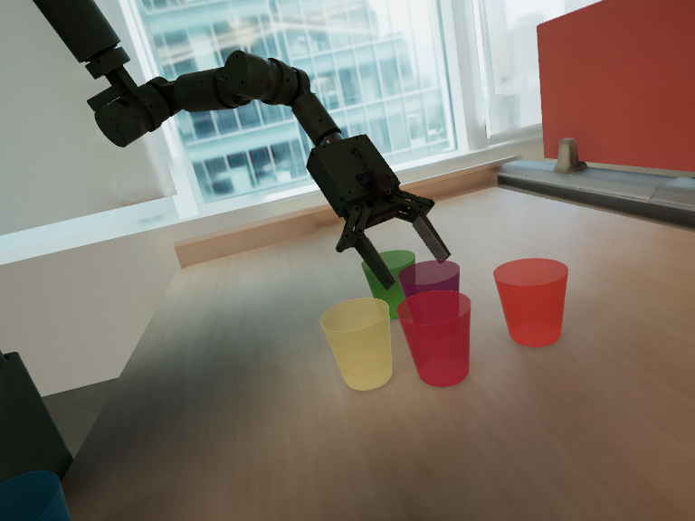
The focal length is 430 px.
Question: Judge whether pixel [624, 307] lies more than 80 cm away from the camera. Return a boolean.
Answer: False

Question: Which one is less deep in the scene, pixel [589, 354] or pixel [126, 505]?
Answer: pixel [126, 505]

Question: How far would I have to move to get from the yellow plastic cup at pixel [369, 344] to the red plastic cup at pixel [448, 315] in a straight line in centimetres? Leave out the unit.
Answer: 10.2

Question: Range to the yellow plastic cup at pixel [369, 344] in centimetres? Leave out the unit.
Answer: 45.0

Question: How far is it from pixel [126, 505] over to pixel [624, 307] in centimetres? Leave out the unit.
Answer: 57.8

